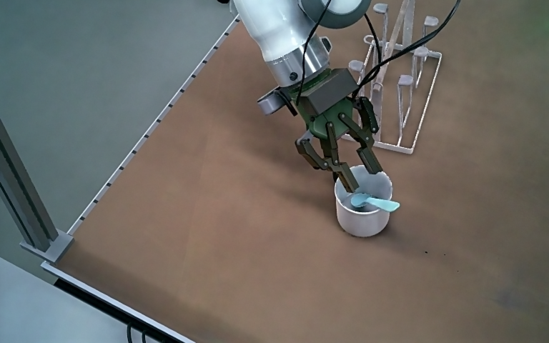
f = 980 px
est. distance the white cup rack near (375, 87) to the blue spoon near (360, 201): 20 cm
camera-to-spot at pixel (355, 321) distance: 155 cm
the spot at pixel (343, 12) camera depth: 136 cm
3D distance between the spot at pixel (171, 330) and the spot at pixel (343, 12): 58 cm
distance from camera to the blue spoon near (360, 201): 166 cm
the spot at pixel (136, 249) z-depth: 165 cm
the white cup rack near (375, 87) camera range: 159 cm
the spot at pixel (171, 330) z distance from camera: 157 cm
